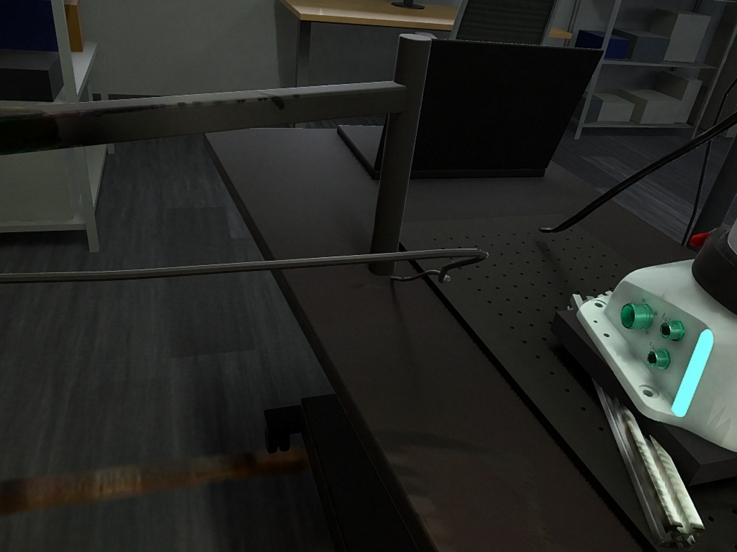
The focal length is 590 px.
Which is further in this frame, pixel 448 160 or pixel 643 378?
pixel 448 160

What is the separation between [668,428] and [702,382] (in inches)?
1.86

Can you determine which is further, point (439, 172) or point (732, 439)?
point (439, 172)

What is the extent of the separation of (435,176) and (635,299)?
54.1 cm

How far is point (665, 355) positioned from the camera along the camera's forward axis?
496 mm

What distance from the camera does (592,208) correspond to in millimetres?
676

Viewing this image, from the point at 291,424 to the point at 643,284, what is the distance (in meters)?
1.019

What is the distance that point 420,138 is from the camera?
3.160 feet

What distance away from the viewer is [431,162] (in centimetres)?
100.7

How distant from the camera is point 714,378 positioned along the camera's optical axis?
45.4cm

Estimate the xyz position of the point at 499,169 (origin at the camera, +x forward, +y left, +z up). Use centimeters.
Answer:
(106.5, -23.7, 19.2)

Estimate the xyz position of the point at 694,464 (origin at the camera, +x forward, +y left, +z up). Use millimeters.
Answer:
(451, -249, -144)

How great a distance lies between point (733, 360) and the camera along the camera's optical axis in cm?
44.4

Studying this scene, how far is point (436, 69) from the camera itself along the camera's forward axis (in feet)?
2.873

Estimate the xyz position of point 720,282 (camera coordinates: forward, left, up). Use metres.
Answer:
(0.451, -0.269, -0.005)

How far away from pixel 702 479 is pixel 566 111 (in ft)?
2.307

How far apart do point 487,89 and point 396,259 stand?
0.734 metres

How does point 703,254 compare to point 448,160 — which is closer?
point 703,254

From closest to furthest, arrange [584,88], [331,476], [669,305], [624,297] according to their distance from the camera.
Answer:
[669,305] → [624,297] → [584,88] → [331,476]

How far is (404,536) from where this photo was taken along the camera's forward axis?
106.6 centimetres

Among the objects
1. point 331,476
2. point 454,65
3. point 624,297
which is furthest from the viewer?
point 331,476

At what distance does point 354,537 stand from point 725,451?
74.3 cm

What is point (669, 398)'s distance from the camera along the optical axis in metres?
0.492
